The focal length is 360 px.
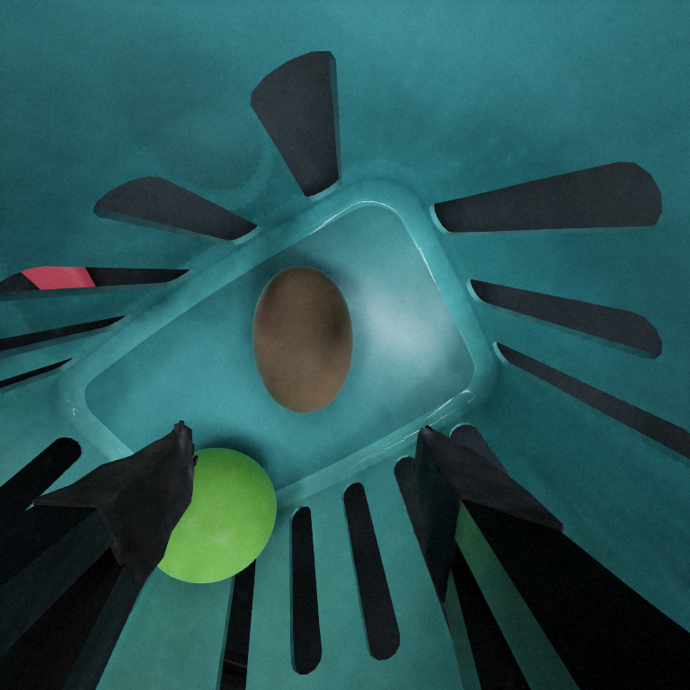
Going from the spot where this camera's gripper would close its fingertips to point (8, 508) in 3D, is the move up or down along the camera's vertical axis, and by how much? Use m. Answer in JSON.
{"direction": "down", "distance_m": 0.060}

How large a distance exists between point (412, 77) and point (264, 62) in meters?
0.029

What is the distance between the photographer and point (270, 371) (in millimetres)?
120

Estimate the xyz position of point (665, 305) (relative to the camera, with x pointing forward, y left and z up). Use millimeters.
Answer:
(67, -60, 7)

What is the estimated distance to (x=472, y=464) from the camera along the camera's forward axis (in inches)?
2.64

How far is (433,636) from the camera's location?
0.120 meters

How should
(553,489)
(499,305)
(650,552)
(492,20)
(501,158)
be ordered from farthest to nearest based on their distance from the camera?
(499,305), (553,489), (650,552), (501,158), (492,20)

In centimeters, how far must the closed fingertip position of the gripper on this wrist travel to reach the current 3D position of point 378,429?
8.9

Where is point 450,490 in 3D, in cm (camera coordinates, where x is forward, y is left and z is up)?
(6.2, -1.8, -2.5)

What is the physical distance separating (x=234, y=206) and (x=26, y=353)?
78 millimetres

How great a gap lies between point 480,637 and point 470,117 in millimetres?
93

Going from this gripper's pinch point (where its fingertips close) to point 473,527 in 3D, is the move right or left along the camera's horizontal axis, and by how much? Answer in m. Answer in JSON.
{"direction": "right", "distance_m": 0.029}

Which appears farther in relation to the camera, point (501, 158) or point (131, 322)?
point (131, 322)

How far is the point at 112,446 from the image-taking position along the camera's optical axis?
16.8 cm

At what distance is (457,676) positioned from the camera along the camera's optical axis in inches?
4.34

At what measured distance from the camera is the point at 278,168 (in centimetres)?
8.0

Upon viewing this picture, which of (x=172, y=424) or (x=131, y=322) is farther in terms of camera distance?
(x=172, y=424)

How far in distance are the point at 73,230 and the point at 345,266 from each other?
92 mm

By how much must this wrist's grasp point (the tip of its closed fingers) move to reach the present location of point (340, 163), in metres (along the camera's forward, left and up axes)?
(0.010, -0.008, 0.076)

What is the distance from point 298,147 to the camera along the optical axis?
0.412ft

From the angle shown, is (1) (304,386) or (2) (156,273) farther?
(2) (156,273)

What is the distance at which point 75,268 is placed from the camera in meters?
0.133

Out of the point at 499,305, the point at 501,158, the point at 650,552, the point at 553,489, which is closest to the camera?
the point at 501,158

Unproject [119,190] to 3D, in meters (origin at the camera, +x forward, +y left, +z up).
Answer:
(0.128, 0.081, 0.056)

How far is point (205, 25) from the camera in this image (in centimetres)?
3.6

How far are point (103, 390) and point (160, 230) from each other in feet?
0.361

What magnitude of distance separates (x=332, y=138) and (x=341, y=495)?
15.4cm
